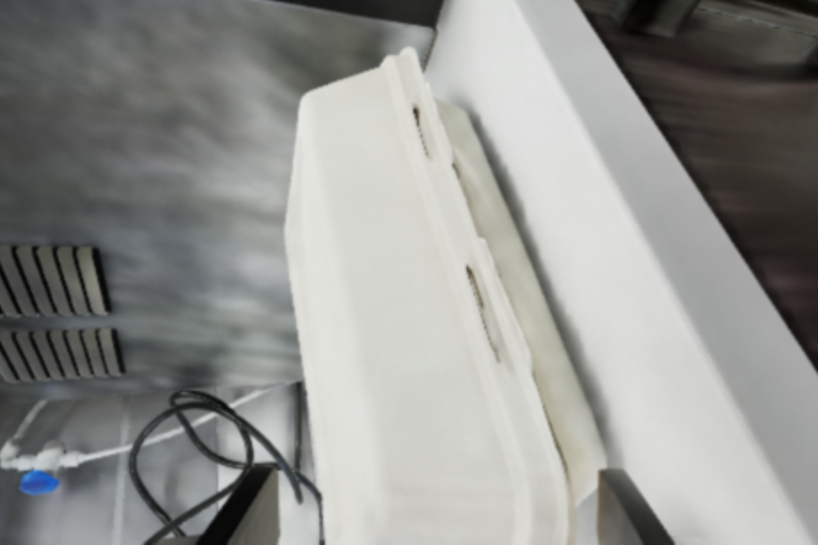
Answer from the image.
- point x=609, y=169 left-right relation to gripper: Right
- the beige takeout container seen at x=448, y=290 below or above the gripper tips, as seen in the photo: Above
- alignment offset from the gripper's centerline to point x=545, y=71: Right: 4.4 centimetres, up: 13.1 centimetres
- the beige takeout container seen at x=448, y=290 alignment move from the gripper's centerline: Right: 0.4 centimetres, up: 5.0 centimetres
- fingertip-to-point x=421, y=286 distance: 6.3 centimetres
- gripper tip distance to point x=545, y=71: 16.0 centimetres
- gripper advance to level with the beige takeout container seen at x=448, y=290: 3.4 centimetres
